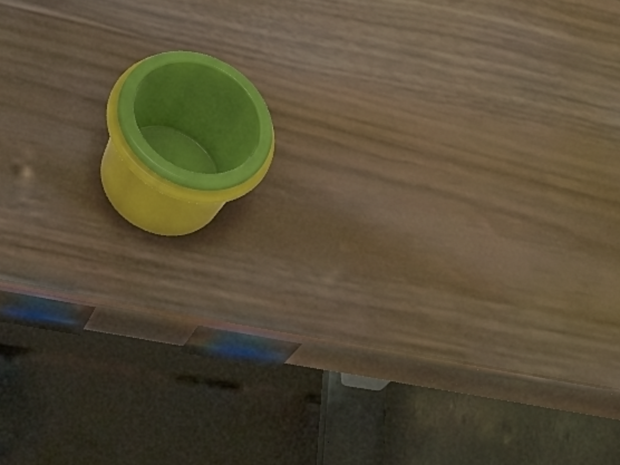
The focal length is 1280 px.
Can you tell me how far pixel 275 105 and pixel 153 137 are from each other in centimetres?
5.4

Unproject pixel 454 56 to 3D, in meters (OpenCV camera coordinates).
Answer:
(0.057, -0.070, 0.512)

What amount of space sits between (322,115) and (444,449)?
33.97 inches

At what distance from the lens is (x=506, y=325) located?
458mm

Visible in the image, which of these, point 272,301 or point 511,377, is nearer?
point 272,301

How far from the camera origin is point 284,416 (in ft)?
4.583

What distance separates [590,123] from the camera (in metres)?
0.523

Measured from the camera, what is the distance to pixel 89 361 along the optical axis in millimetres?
1339

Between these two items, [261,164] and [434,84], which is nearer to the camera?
[261,164]

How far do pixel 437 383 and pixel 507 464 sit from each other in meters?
0.736

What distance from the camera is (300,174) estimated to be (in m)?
0.455

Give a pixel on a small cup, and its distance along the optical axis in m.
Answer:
(184,94), 0.422 m

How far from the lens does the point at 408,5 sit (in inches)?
20.34

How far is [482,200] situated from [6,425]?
89.4cm

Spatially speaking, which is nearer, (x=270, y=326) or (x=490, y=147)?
(x=270, y=326)

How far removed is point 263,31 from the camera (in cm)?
48.1

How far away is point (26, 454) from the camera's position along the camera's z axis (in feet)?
4.149

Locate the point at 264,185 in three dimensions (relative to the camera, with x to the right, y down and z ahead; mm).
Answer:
(-16, -16, 447)
